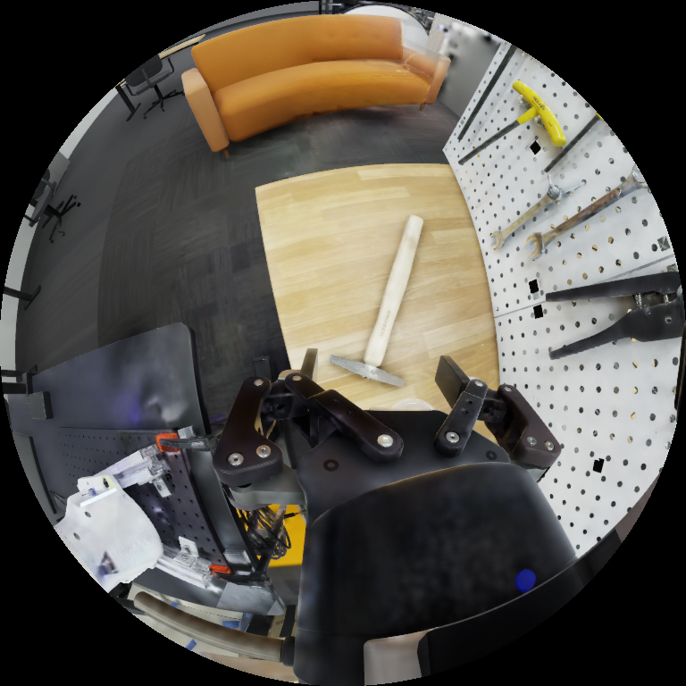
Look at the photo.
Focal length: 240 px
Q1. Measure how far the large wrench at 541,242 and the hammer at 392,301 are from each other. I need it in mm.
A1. approx. 218mm

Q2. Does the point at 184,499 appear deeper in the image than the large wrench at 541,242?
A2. yes

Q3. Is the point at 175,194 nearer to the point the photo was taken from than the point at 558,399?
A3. no

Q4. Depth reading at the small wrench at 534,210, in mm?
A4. approx. 202mm

